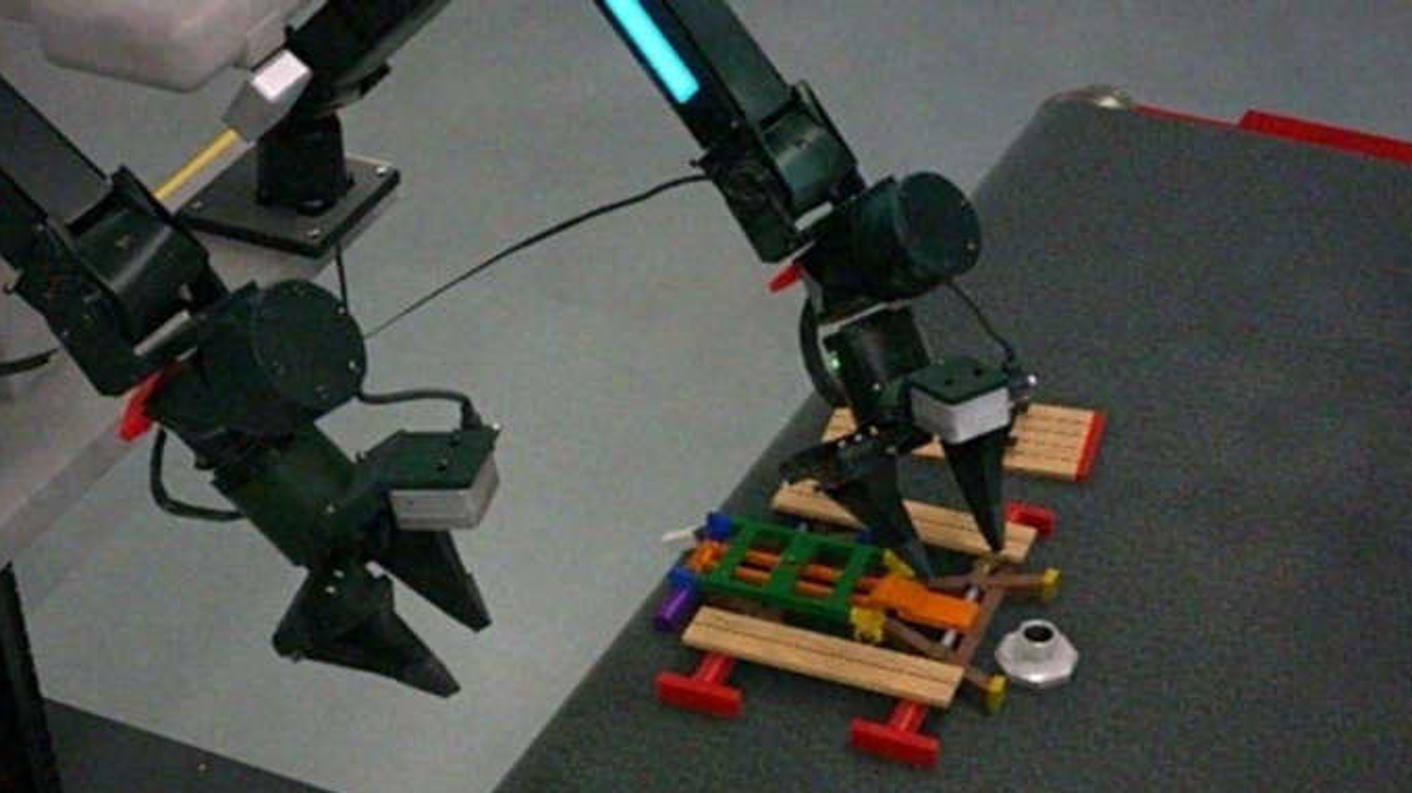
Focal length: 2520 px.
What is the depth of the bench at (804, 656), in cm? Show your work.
True span ≈ 16.5 cm
Edge pixels: (687, 628), (954, 692)
Span in pixels = √((954 - 687)² + (692 - 628)²) = 275 px
Depth = focal length × true span / span in pixels = 2520 × 16.5 / 275 = 151.2 cm
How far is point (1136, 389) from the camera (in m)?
1.722
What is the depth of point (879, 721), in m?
1.457
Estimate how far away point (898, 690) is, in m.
1.443
